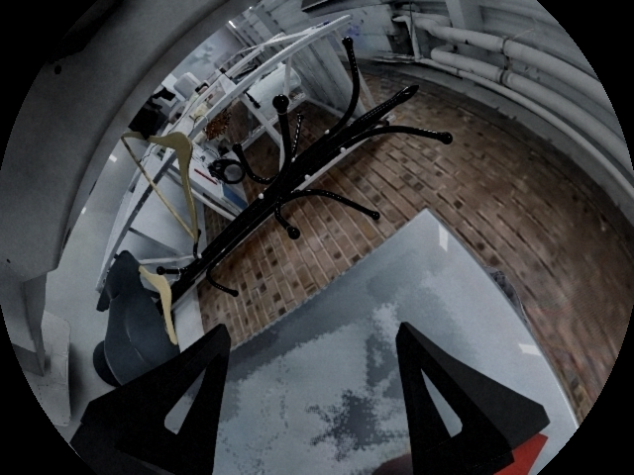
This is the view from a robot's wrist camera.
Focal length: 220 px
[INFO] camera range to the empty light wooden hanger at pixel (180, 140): 447 mm
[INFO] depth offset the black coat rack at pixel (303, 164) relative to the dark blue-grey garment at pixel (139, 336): -73 mm
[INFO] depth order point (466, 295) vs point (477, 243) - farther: point (477, 243)
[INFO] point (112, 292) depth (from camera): 568 mm
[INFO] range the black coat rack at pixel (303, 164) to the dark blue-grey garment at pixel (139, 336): 737 mm
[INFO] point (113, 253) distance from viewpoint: 836 mm
